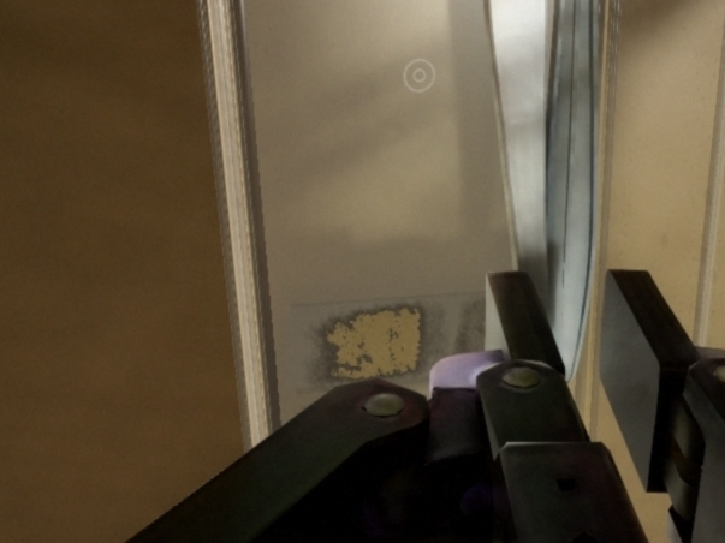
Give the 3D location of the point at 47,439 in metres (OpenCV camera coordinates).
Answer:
(-0.060, 0.032, 0.185)

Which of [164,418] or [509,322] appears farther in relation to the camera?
[164,418]

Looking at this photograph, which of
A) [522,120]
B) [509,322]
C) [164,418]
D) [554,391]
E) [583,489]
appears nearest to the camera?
[583,489]

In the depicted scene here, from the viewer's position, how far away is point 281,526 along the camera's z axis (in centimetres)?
9.9

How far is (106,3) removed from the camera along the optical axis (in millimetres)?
160

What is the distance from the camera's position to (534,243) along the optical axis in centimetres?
17.5

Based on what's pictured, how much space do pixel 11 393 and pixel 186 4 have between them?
0.078 m

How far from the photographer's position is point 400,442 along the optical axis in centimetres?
11.4

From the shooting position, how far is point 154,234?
176 mm

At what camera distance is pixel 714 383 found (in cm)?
12.2

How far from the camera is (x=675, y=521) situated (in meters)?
0.131

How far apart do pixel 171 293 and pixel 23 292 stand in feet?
0.084

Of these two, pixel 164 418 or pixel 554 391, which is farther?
pixel 164 418

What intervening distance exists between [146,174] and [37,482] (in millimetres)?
65

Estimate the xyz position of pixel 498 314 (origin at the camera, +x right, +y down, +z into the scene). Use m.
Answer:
(0.021, 0.007, 0.150)

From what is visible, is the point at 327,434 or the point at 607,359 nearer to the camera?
the point at 327,434

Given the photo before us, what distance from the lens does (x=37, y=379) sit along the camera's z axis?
0.181m

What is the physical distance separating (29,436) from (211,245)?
5.1 centimetres

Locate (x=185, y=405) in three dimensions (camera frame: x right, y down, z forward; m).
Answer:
(-0.034, 0.026, 0.189)

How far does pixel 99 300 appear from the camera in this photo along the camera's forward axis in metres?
0.178

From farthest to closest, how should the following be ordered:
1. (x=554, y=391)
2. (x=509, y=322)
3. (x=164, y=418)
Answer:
1. (x=164, y=418)
2. (x=509, y=322)
3. (x=554, y=391)

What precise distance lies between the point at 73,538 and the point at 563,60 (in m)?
0.132
